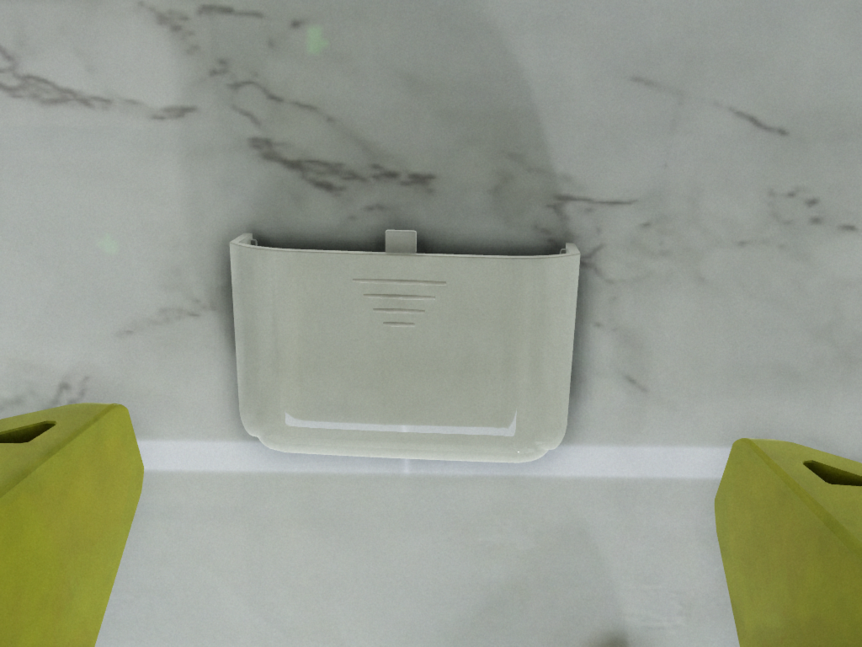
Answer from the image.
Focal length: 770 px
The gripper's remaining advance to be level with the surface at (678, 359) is three centimetres.
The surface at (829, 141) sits eight centimetres from the gripper's fingertips.
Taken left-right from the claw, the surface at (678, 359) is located four centimetres to the right.
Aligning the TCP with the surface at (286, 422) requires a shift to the left.
